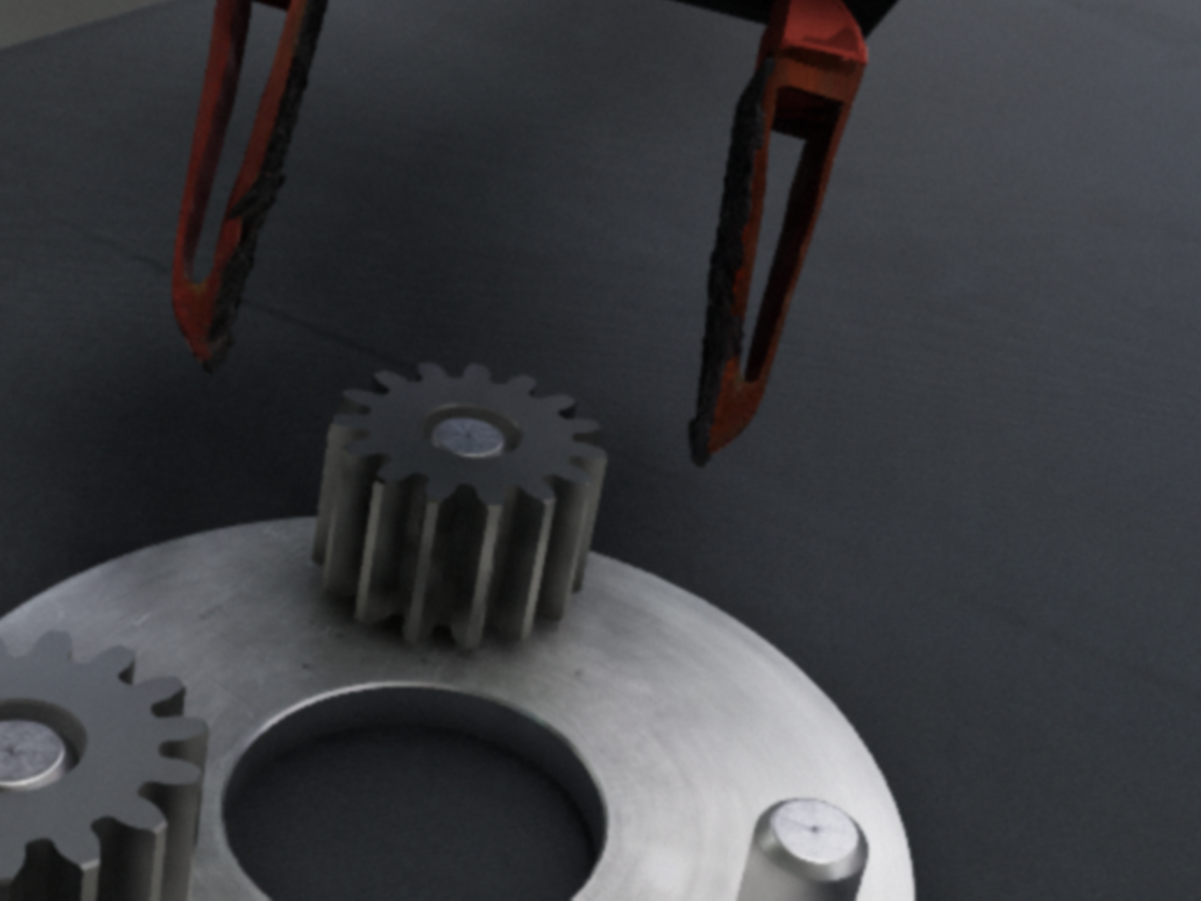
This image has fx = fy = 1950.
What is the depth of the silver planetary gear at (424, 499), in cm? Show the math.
Physical size ≈ 4.2 cm
Edges: (321, 486), (593, 522)
Apparent size = √((593 - 321)² + (522 - 486)²) = 274 px
Depth = focal length × physical size / apparent size = 1950 × 4.2 / 274 = 29.9 cm
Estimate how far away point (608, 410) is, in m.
0.383
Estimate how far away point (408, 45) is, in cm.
54.0
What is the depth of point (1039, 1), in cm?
72.0
